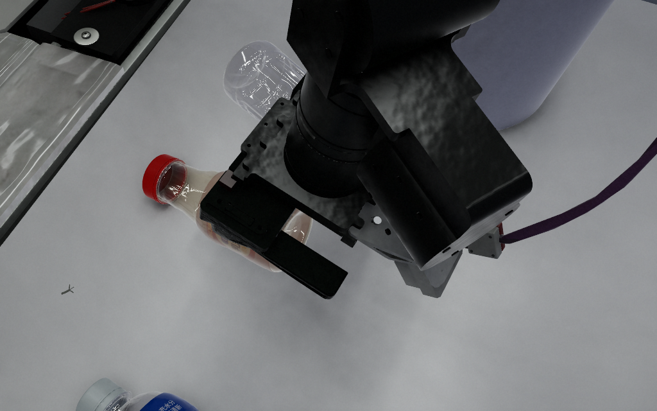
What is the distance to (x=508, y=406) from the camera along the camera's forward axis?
47.4cm

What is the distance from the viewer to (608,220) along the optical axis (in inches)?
22.41

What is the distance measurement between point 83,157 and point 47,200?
0.052m

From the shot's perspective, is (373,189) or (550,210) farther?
(550,210)

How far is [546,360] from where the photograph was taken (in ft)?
1.624

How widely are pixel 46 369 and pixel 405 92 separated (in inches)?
14.09

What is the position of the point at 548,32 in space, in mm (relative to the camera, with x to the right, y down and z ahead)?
(173, -136, 487)

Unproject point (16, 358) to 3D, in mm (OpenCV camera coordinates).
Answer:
(-236, 116, 469)

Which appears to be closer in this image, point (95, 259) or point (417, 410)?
point (417, 410)

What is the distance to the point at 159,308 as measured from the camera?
49.7cm

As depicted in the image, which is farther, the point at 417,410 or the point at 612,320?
the point at 612,320

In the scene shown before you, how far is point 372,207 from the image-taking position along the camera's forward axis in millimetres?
389

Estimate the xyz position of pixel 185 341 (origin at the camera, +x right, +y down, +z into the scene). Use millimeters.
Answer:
(-112, 106, 485)

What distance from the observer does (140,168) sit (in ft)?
1.860

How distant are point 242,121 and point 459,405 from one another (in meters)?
0.325

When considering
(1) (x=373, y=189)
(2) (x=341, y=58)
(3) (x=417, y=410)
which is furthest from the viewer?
(3) (x=417, y=410)

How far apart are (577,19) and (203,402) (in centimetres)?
41.0

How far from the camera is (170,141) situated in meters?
0.585

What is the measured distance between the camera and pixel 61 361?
0.470 meters

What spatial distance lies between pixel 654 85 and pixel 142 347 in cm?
57.9

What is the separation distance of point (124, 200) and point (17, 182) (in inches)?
3.55

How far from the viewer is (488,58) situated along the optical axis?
513mm

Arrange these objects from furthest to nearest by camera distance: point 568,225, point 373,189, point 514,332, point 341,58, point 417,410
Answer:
point 568,225 → point 514,332 → point 417,410 → point 373,189 → point 341,58
